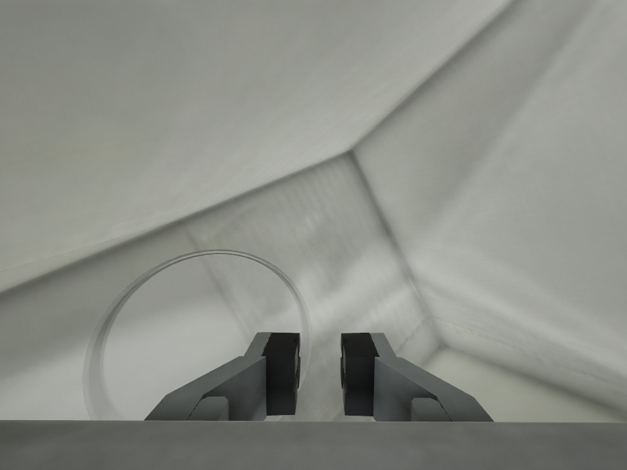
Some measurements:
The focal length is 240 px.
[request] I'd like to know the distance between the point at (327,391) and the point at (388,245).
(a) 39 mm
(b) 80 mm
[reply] b
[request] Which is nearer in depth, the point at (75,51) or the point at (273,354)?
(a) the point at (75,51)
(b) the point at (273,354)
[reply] a
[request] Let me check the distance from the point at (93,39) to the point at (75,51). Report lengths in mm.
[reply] 2 mm
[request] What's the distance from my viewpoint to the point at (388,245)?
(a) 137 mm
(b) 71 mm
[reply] a
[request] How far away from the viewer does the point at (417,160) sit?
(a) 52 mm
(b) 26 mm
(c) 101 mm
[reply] c
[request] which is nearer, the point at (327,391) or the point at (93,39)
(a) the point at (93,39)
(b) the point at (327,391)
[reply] a
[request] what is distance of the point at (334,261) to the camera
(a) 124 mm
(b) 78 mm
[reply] a
